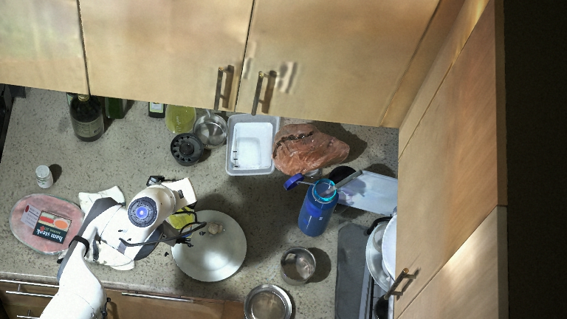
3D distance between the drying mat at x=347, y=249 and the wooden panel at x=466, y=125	4 feet
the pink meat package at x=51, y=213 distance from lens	10 feet
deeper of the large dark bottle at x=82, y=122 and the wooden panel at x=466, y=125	the large dark bottle
